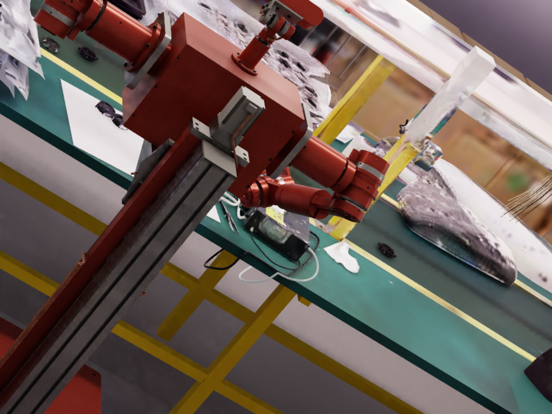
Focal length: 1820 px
How far is point column 290, row 92 from where the picture was taken?
3.86 m
How far away does the black cord at column 206, row 267 sit from the point where this was shot?
4.36 m
I'd like the distance from the camera to the rectangular block at column 459, row 87.
4.51 m
Does point column 86, row 356 appear deeper in the image than the white tissue at column 338, row 248?
no
Point column 104, row 54 — depth?
4.69 m
